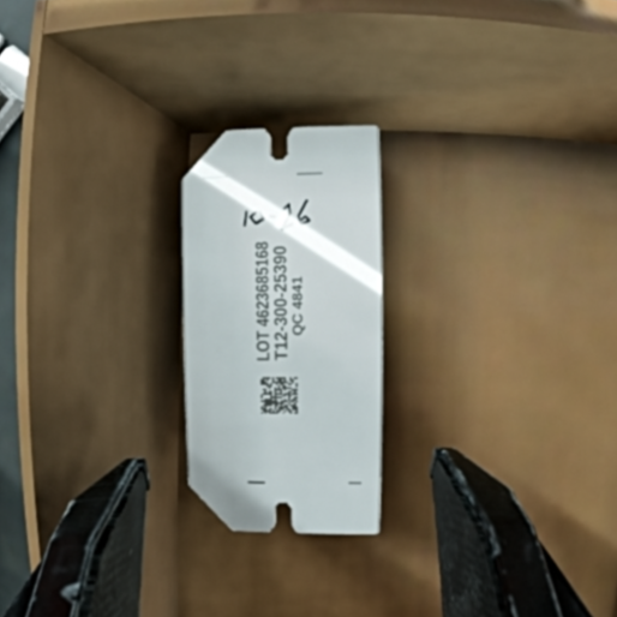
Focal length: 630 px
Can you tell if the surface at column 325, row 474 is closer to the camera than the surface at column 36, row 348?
No.
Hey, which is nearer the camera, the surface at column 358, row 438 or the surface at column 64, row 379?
The surface at column 64, row 379, by the look of it.
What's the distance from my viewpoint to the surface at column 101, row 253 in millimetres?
The depth is 112 mm.
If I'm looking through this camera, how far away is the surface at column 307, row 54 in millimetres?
It's 102 mm away.
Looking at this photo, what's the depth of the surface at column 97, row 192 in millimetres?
110 mm or so.
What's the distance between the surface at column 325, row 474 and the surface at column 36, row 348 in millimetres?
approx 62 mm
